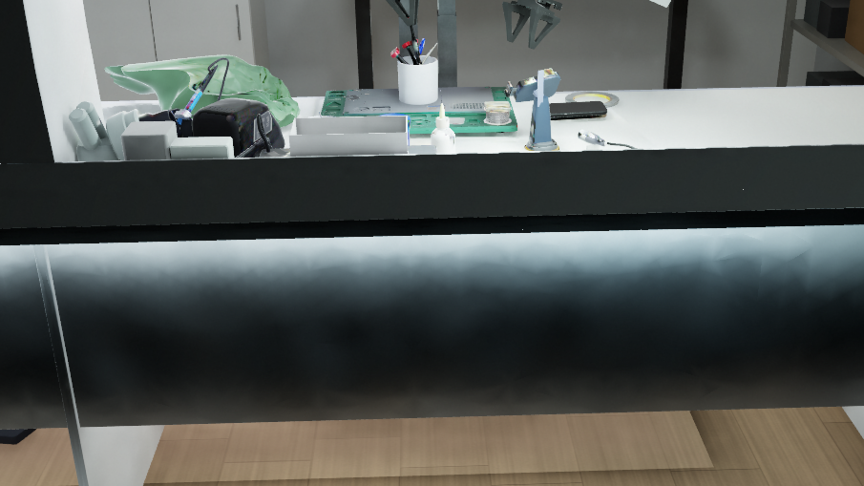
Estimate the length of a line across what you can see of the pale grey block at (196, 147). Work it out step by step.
Real size ~ 10.0 cm
Opposite edges: (169, 148), (232, 147)
Size in pixels = sqrt((232 - 169)**2 + (148 - 147)**2) = 63 px
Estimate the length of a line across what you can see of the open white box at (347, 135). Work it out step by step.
Real size ~ 18.9 cm
Opposite edges: (289, 137), (407, 134)
Size in pixels = sqrt((407 - 289)**2 + (137 - 134)**2) = 118 px
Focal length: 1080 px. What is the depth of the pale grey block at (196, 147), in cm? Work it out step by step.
Depth = focal length * real size / size in pixels = 1080 * 10.0 / 63 = 171.4 cm
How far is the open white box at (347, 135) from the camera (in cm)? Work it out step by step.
Depth = focal length * real size / size in pixels = 1080 * 18.9 / 118 = 173.0 cm
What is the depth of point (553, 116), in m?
2.225
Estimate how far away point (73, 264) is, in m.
1.810
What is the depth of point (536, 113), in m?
2.042
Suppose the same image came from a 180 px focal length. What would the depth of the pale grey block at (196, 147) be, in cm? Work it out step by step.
Depth = focal length * real size / size in pixels = 180 * 10.0 / 63 = 28.6 cm
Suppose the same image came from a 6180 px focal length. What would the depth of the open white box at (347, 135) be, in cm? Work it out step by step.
Depth = focal length * real size / size in pixels = 6180 * 18.9 / 118 = 989.8 cm
